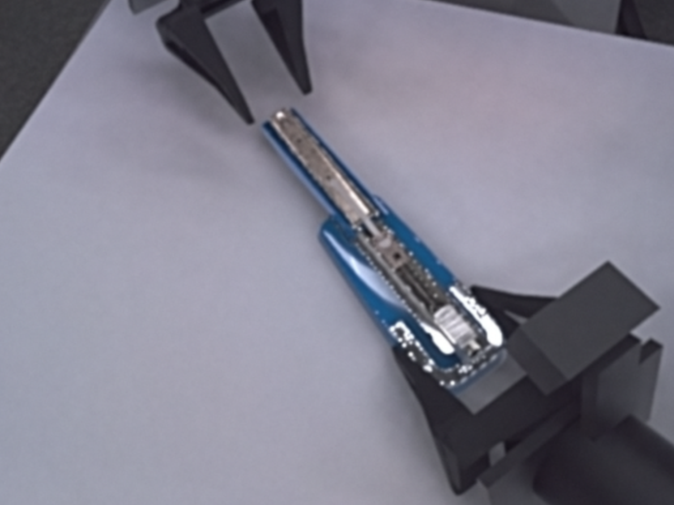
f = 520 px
The distance from the camera to pixel (274, 90) is 16.0 in.
The depth of the blue stapler at (405, 282) is 12.4 in.
Measured from the camera, the farther of pixel (557, 98) and pixel (63, 30) is pixel (63, 30).
The distance from the camera to pixel (157, 379) comes out to 12.5 in.
